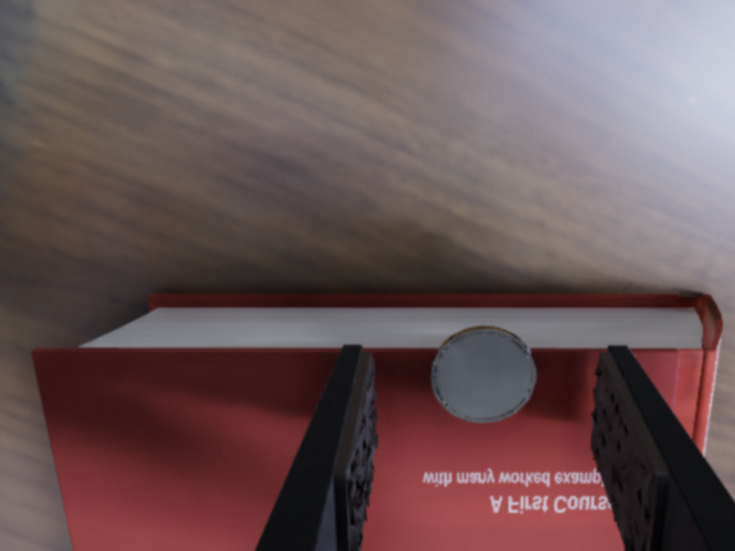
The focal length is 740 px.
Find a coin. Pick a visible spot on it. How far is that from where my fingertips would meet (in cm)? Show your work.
Where the fingertips would meet: at (484, 400), depth ≈ 16.2 cm
Coin: at (501, 383), depth ≈ 17.0 cm
Ahead = object depth - fingertip depth = 17.0 - 16.2 = 0.8 cm
Right of the fingertips ≈ 0.4 cm
Down from the fingertips ≈ -0.3 cm
Total distance = sqrt(ahead^2 + right^2 + down^2) = sqrt(0.8^2 + 0.4^2 + (-0.3)^2) = 0.9 cm
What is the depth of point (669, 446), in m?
0.121
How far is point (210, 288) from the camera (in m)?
0.204
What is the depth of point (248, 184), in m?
0.194
